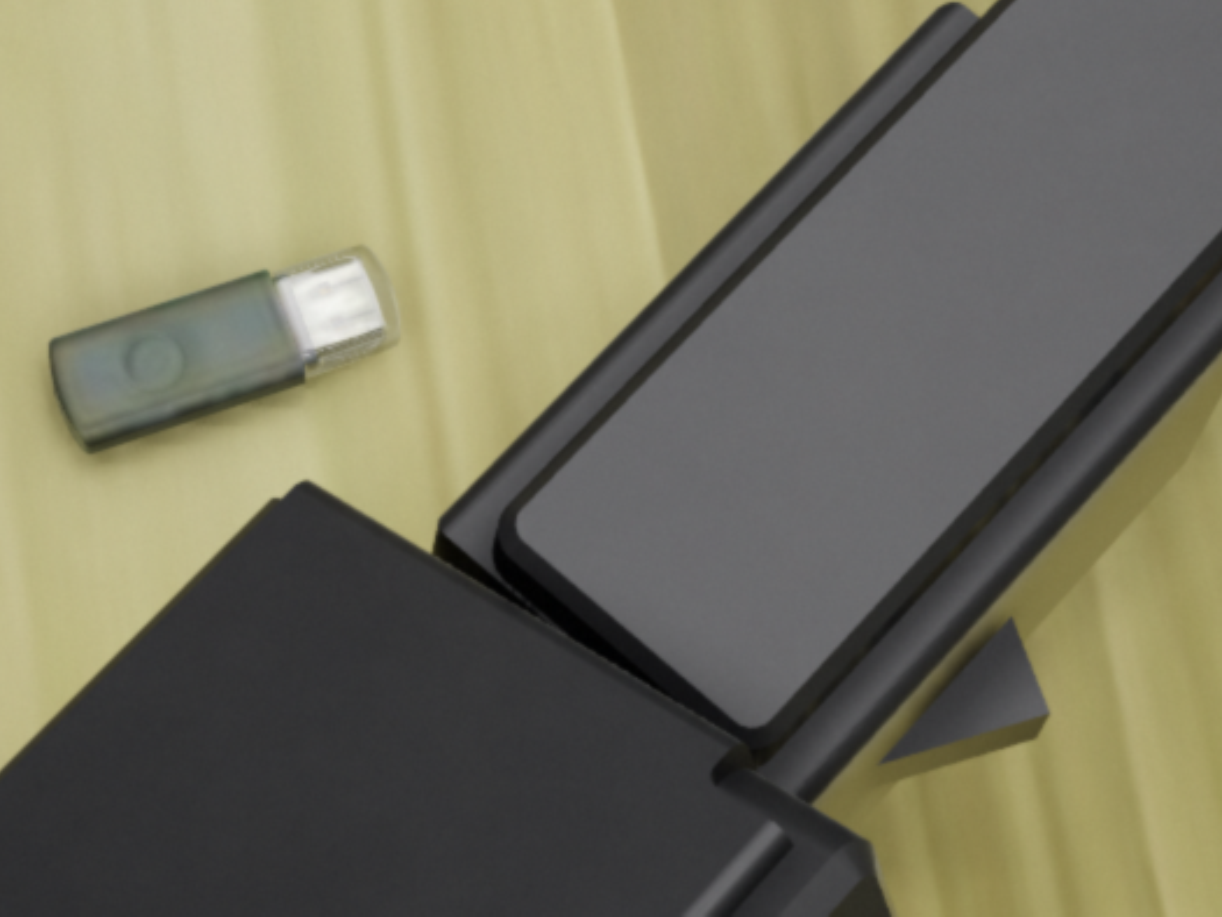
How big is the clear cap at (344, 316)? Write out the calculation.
True size ≈ 1.7 cm
Edges: (324, 253), (358, 360)
Size in the image = √((358 − 324)² + (360 − 253)²) = 112 px
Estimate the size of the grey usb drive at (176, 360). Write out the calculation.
True size ≈ 3.8 cm
Edges: (55, 401), (290, 323)
Size in the image = √((290 − 55)² + (401 − 323)²) = 248 px
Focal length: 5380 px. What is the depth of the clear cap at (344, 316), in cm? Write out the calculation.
Distance = focal length × true size / size in the image = 5380 × 1.7 / 112 = 81.7 cm
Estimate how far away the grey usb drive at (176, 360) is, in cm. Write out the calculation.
Distance = focal length × true size / size in the image = 5380 × 3.8 / 248 = 82.4 cm
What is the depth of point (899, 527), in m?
0.65
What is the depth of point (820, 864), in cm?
60.4
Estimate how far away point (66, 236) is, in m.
0.83
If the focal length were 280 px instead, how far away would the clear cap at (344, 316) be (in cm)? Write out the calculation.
Distance = focal length × true size / size in the image = 280 × 1.7 / 112 = 4.2 cm
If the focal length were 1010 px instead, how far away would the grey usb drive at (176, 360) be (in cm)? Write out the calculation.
Distance = focal length × true size / size in the image = 1010 × 3.8 / 248 = 15.5 cm
